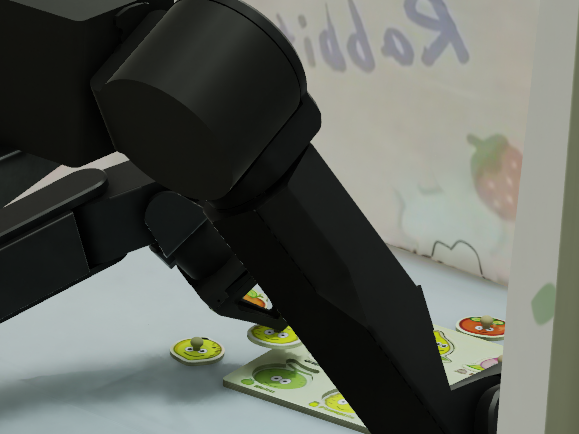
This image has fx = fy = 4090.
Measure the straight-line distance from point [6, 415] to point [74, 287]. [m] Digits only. 0.28
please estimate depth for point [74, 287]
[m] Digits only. 3.81
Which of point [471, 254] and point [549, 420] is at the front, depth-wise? point [549, 420]
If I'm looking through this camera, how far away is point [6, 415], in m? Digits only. 3.55
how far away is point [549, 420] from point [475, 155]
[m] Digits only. 1.14
